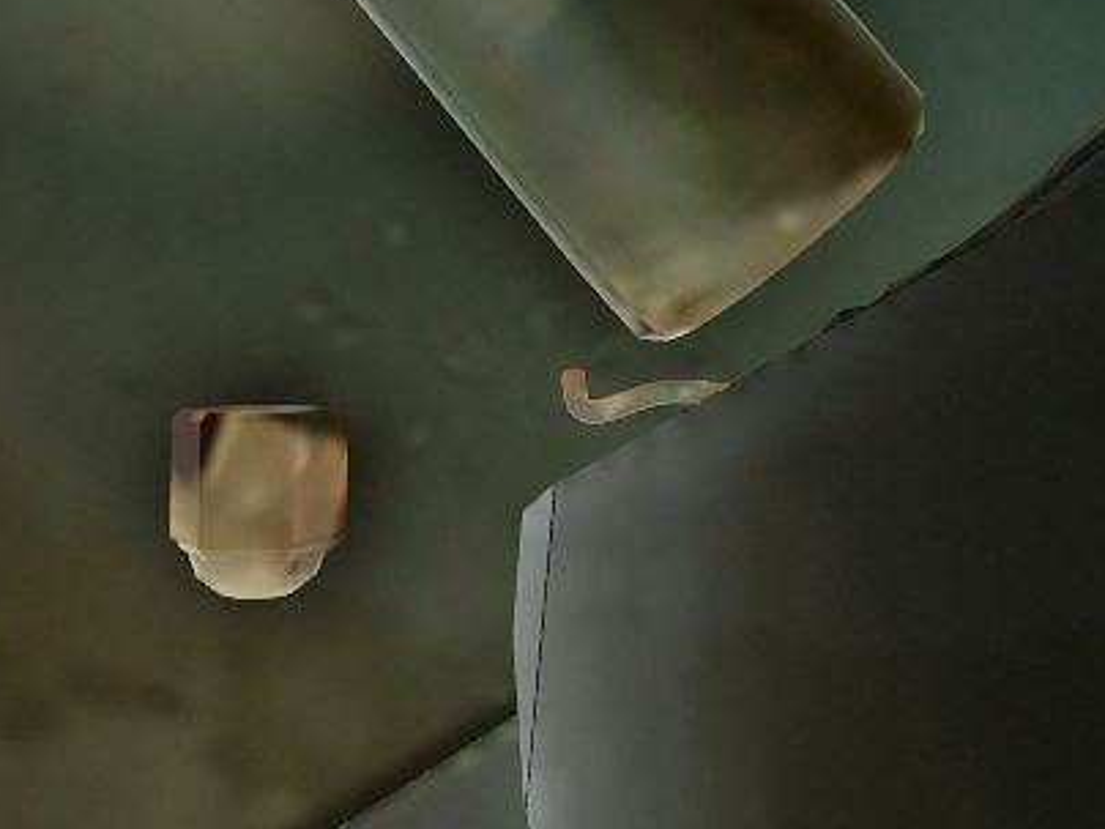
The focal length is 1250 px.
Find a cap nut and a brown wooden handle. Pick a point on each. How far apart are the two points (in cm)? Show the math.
Cap nut: pixel (244, 523), depth ≈ 13.0 cm
Brown wooden handle: pixel (720, 149), depth ≈ 10.9 cm
Difference in the image plane ≈ 5.7 cm
Depth difference = 13.0 - 10.9 = 2.1 cm
Distance = √(difference in the image plane² + depth difference²) = √(5.7² + 2.1²) = 6.1 cm
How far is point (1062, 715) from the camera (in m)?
0.019
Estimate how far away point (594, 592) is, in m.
0.054
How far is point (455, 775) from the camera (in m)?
0.146
